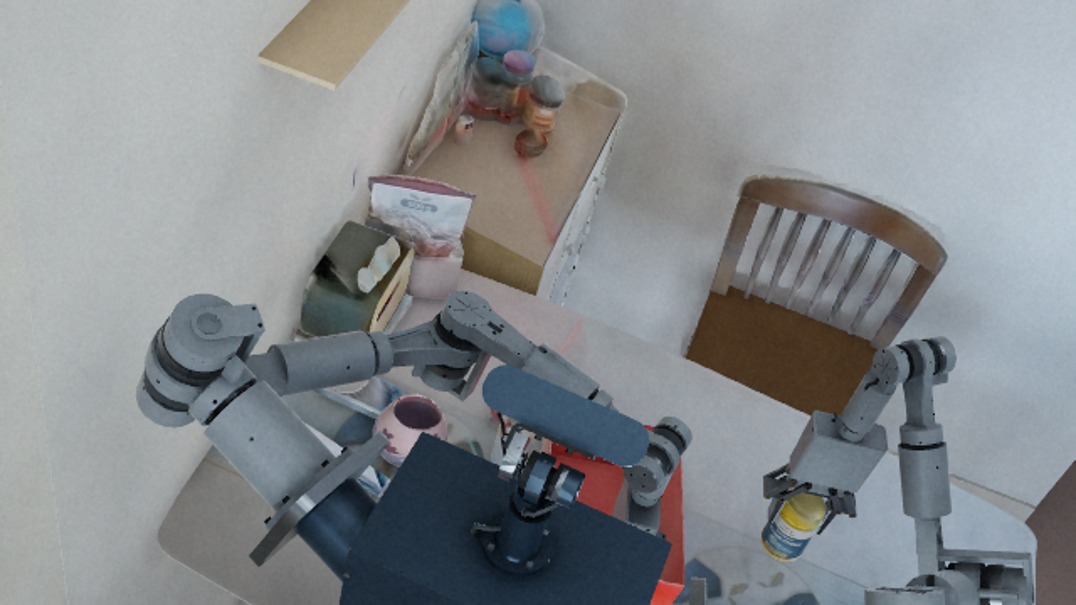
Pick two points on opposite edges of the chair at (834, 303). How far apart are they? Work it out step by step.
Real size ≈ 42.3 cm
Opposite edges: (721, 251), (897, 333)
Apparent size = √((897 - 721)² + (333 - 251)²) = 194 px
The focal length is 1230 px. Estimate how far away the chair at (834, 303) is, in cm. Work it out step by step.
Depth = focal length · real size / apparent size = 1230 · 42.3 / 194 = 268.2 cm
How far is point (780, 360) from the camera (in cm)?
263.8
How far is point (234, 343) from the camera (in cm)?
122.3
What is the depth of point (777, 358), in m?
2.64
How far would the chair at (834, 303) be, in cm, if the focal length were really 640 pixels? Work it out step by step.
Depth = focal length · real size / apparent size = 640 · 42.3 / 194 = 139.5 cm
